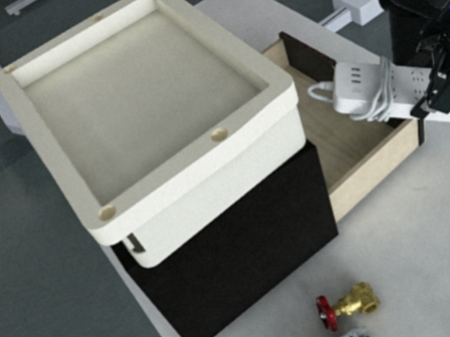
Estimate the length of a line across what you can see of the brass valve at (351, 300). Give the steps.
Actual span ≈ 7.8 cm
Edges: (319, 317), (372, 290)
Apparent span = √((372 − 319)² + (317 − 290)²) = 59 px
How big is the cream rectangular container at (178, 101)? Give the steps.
Actual span ≈ 26.8 cm
Edges: (56, 181), (262, 54)
Apparent span = √((262 − 56)² + (181 − 54)²) = 242 px
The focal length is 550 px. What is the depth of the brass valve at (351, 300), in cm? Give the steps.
Distance = focal length × actual span ÷ apparent span = 550 × 7.8 ÷ 59 = 72.7 cm
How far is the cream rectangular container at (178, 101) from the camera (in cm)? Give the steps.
Distance = focal length × actual span ÷ apparent span = 550 × 26.8 ÷ 242 = 60.9 cm
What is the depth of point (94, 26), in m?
0.785
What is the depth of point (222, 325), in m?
0.755
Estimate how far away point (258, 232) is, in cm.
70.6
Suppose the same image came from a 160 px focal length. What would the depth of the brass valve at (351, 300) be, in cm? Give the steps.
Distance = focal length × actual span ÷ apparent span = 160 × 7.8 ÷ 59 = 21.2 cm
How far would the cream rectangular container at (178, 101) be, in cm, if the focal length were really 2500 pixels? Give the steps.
Distance = focal length × actual span ÷ apparent span = 2500 × 26.8 ÷ 242 = 276.9 cm
